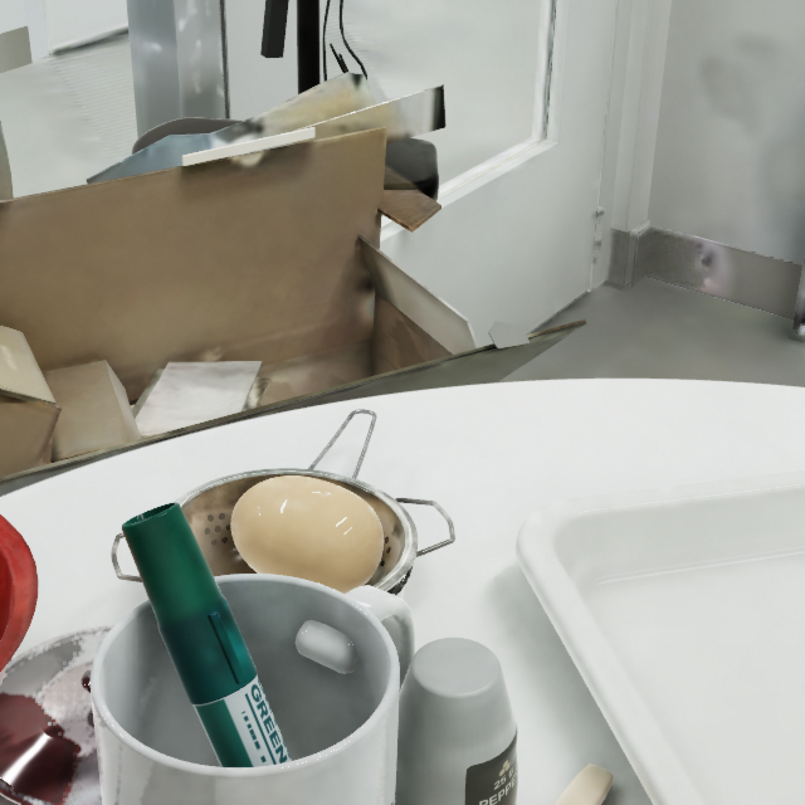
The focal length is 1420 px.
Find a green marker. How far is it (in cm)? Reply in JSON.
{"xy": [248, 745], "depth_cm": 39.3}
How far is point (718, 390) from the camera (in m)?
0.708
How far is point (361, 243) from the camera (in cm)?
105.8
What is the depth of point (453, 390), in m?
0.704
